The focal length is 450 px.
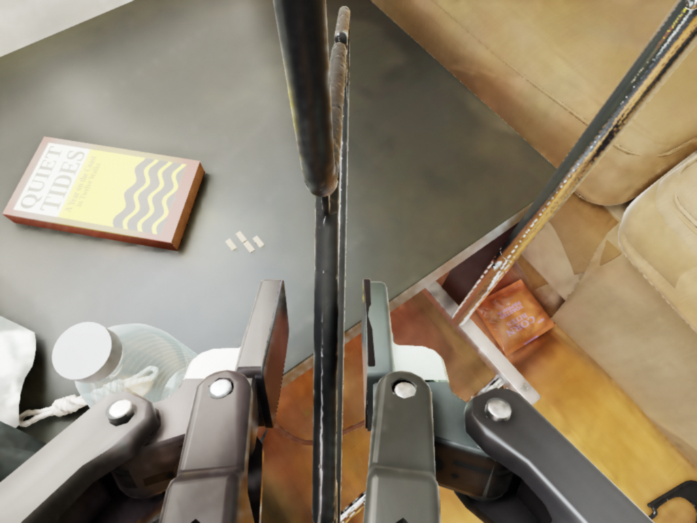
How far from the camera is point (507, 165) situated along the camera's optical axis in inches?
20.32

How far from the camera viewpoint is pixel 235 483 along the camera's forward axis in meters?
0.073

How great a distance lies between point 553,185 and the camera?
1.318 ft

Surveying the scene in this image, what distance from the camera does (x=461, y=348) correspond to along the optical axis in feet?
2.909

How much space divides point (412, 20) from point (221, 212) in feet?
1.578

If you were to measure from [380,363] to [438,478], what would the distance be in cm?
2.7

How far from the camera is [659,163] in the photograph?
1.808ft

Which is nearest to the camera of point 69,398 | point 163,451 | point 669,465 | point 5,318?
point 163,451

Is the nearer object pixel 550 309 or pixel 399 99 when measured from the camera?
pixel 399 99

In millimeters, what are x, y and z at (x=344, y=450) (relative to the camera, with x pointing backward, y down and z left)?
(-811, 342, 8)

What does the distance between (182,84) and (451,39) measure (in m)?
0.399

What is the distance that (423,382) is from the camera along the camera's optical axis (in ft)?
0.311

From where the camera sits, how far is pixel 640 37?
59.4 centimetres

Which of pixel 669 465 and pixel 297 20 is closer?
pixel 297 20

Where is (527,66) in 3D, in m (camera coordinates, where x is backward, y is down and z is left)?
(-0.604, -0.263, -0.242)

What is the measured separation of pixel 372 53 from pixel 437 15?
0.561 feet

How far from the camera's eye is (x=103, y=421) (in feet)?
0.288

